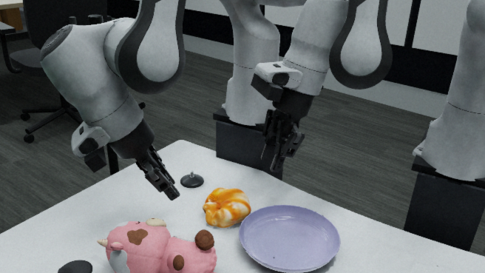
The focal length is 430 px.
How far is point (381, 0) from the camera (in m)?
0.67
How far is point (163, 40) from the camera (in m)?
0.61
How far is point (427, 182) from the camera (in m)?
0.92
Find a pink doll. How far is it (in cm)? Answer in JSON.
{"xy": [134, 241], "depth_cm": 69.7}
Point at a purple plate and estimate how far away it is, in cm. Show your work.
Location: (299, 245)
Edge pixels: (239, 238), (340, 238)
Apparent size = 340 - 239 = 101 px
Physical size ≈ 19.5 cm
Depth = focal length · physical size / apparent size = 430 · 19.5 / 101 = 83.0 cm
